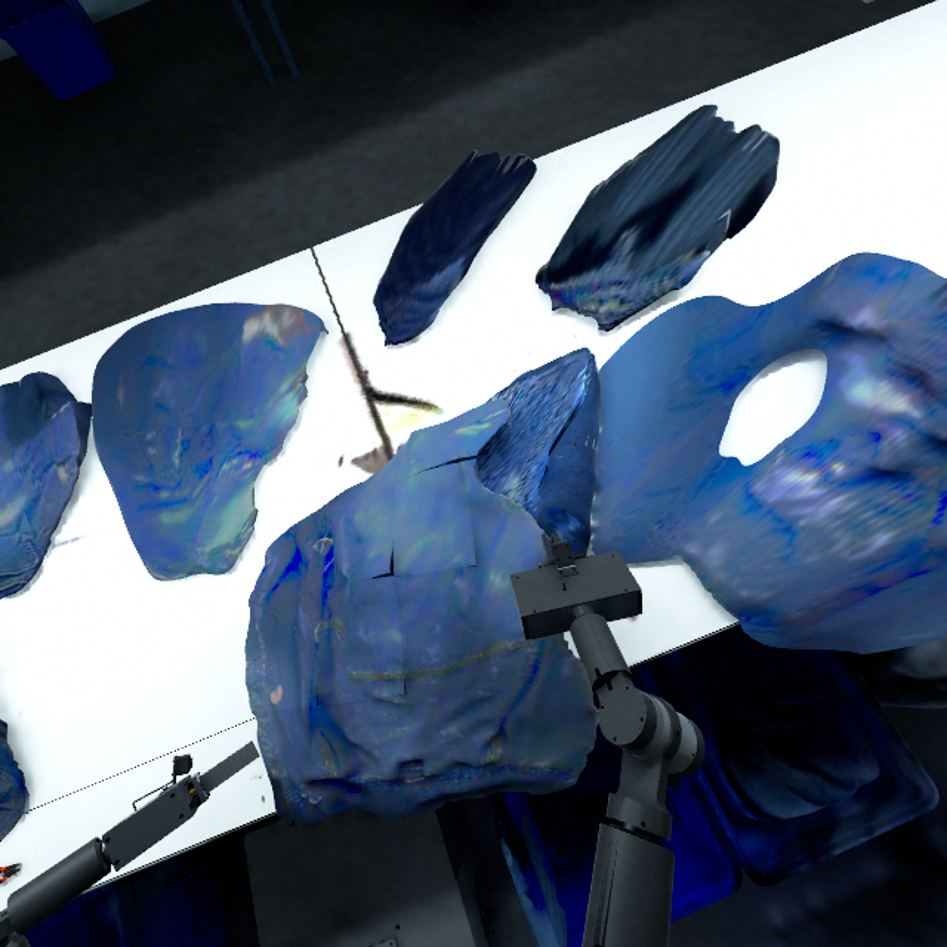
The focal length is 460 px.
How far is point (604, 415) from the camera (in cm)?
99.2
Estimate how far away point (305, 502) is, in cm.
104.9
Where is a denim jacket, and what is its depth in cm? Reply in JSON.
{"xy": [416, 742], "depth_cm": 69.3}
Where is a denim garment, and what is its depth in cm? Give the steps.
Position in the image: (181, 441)
Opposite edges: (135, 547), (232, 302)
Span in pixels = sqrt((232 - 135)^2 + (547 - 302)^2) = 264 px
Physical span: about 64.1 cm
Depth = focal length * physical span / span in pixels = 460 * 64.1 / 264 = 111.7 cm
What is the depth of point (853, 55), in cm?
131.7
